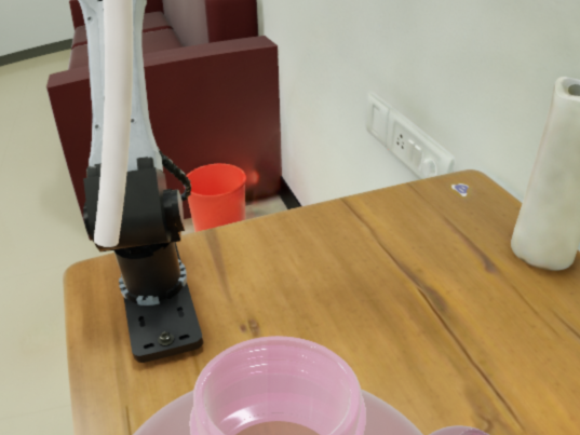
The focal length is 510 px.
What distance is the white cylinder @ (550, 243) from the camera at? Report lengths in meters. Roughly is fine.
0.53
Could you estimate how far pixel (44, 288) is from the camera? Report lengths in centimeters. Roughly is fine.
154
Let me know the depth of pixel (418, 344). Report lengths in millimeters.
466
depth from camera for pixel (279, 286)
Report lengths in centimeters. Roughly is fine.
54
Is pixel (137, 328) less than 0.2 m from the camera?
no
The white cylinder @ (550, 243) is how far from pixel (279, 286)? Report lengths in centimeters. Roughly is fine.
31
